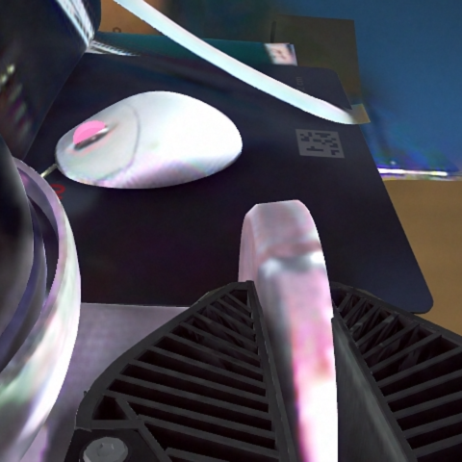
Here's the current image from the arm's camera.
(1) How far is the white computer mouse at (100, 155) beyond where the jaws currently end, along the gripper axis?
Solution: To be level with the white computer mouse at (100, 155), the gripper must still advance 19.2 centimetres.
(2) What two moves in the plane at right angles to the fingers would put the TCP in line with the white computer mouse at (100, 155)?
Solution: Lining up the fingers on the white computer mouse at (100, 155) means moving them 7.0 centimetres left and 0.3 centimetres up.
